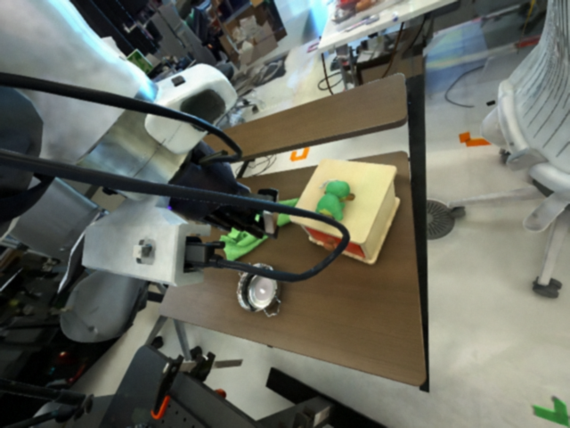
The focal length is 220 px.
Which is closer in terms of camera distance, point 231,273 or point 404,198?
point 404,198

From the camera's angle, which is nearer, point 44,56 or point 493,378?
point 44,56

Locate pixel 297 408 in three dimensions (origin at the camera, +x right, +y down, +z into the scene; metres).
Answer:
(0.039, 0.626, 0.700)

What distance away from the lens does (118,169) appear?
146 millimetres

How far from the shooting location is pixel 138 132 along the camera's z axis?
0.14m

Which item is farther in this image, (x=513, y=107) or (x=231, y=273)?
(x=513, y=107)

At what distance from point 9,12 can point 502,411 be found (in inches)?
48.82

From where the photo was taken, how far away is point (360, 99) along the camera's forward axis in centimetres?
46.6

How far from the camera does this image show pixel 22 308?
96.9cm

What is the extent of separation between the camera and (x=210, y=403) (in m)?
0.41

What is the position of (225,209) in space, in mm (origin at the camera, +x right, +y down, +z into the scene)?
(-65, -4, 239)

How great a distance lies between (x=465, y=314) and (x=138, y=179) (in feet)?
3.77

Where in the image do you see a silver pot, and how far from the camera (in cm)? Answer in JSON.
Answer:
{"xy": [251, 298], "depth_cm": 49.0}

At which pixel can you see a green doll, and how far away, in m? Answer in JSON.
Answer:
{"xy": [326, 206], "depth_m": 0.353}

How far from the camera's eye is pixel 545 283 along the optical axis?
726 mm

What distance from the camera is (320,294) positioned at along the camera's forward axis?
16.81 inches

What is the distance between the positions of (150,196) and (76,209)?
1193mm

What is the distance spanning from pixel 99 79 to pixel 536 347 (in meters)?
1.24

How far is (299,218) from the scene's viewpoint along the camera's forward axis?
0.40m

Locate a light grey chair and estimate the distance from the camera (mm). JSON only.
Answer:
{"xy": [529, 127], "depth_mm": 558}
